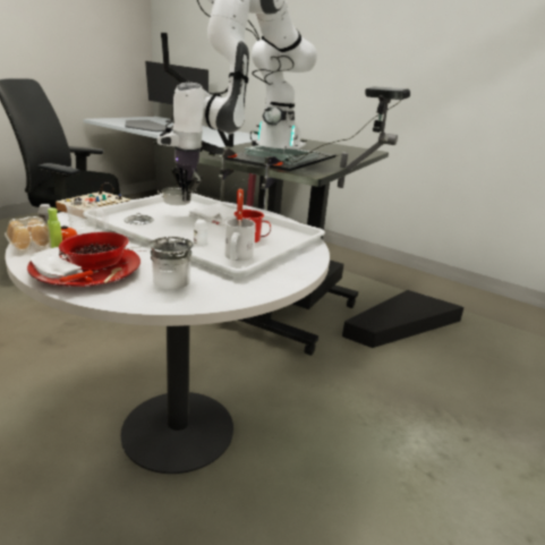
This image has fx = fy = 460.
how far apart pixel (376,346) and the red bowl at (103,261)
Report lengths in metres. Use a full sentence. A string stretched from pixel (376,346) to the red bowl at (103,261) would measure 1.55 m.
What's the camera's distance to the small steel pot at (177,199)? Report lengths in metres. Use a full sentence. The small steel pot at (177,199) has a depth from the camera of 1.47 m.
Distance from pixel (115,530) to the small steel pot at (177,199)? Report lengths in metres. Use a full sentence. The small steel pot at (177,199) and pixel (115,530) are 0.98 m apart.
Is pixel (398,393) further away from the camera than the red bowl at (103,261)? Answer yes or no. yes
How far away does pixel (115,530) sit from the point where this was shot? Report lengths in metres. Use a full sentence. In camera coordinates, pixel (115,530) has a depth of 1.31 m.
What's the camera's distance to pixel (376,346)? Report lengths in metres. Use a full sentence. Pixel (376,346) lies at roughly 2.29 m from the camera.
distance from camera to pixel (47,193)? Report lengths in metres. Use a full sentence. From where the picture was taken, pixel (47,193) is about 2.67 m away.
